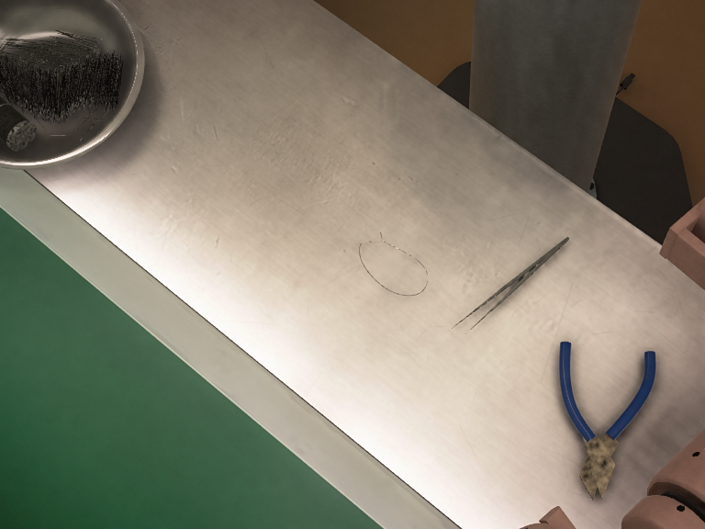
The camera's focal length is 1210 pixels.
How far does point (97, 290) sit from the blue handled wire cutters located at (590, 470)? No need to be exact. 44 centimetres
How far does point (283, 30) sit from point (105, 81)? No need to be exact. 17 centimetres
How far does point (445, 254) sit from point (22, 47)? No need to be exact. 45 centimetres
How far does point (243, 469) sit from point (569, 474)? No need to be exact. 26 centimetres
